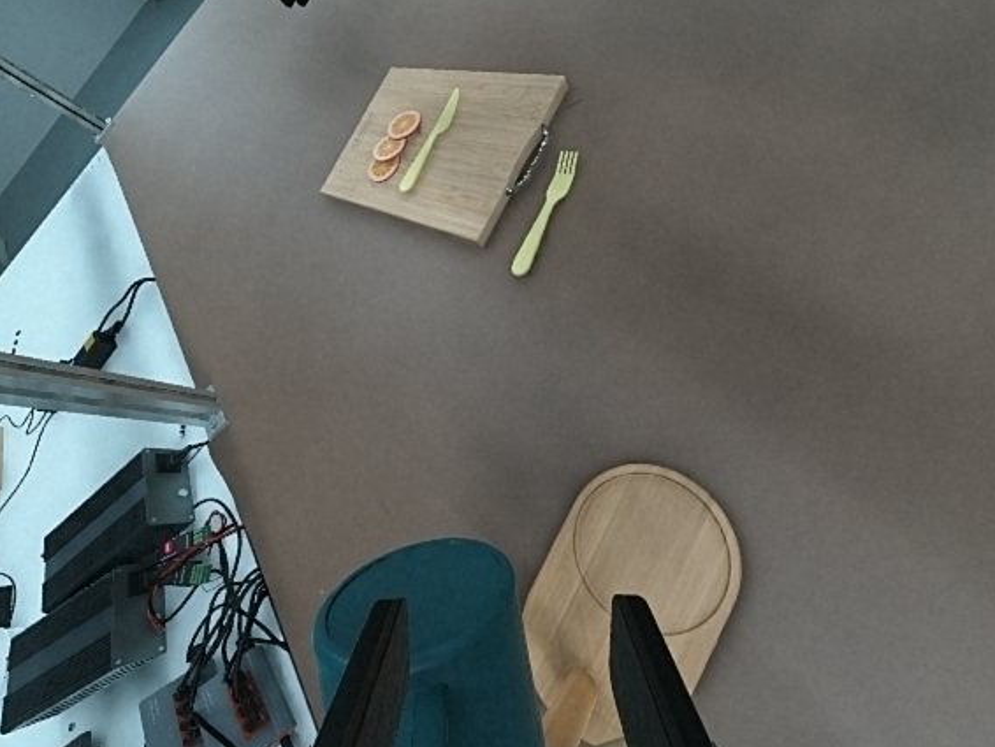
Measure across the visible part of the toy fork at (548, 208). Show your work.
Physical span: about 15.8 cm
Opposite edges: (519, 275), (573, 152)
Span in the image = sqrt((573 - 519)^2 + (275 - 152)^2) = 134 px
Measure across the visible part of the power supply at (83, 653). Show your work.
Physical span: about 12.7 cm
Opposite edges: (57, 608), (103, 687)
Span in the image = sqrt((103 - 57)^2 + (687 - 608)^2) = 91 px
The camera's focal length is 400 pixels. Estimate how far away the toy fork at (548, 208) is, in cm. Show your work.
Depth = focal length * physical span / span in the image = 400 * 15.8 / 134 = 47.2 cm
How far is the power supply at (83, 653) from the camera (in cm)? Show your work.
Depth = focal length * physical span / span in the image = 400 * 12.7 / 91 = 55.8 cm
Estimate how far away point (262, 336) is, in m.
0.62
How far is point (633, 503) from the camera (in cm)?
34.1
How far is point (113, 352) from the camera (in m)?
0.82
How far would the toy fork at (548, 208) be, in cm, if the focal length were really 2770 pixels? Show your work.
Depth = focal length * physical span / span in the image = 2770 * 15.8 / 134 = 326.6 cm
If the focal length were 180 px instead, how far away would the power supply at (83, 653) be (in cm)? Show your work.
Depth = focal length * physical span / span in the image = 180 * 12.7 / 91 = 25.1 cm
